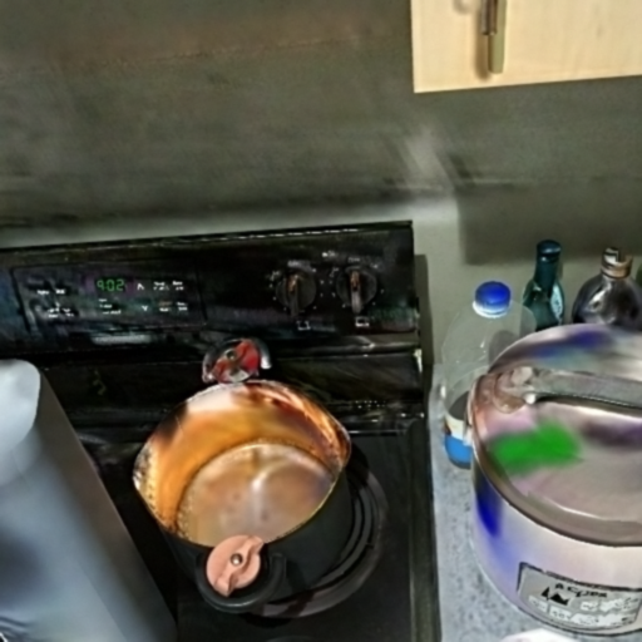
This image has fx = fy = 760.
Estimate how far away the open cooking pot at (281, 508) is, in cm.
87.2
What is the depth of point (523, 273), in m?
1.041
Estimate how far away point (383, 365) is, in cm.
100.0
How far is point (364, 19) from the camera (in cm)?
81.9
